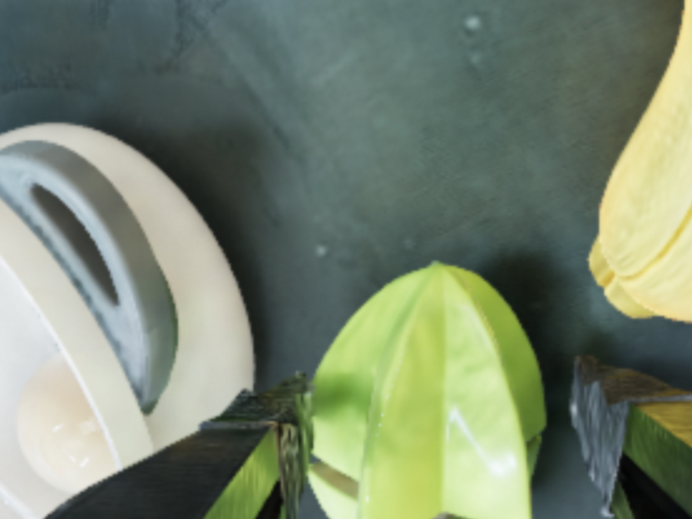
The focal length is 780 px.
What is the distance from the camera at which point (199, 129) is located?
0.18m

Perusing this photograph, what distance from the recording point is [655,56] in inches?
4.60

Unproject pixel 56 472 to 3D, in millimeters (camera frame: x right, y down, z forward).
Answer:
(-76, 53, 188)

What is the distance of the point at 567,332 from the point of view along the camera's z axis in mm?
146

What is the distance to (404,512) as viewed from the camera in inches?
5.23

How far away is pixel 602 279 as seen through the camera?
0.388 ft

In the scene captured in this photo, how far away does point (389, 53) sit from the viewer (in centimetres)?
14.3

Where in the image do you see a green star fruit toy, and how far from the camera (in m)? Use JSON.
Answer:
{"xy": [407, 392], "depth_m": 0.126}

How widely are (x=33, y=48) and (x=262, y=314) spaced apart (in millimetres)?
97

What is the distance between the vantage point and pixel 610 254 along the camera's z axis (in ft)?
0.35

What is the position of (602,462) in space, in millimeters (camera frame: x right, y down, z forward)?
(45, 35, 127)

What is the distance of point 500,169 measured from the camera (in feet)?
0.46

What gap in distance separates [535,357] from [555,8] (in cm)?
6.6
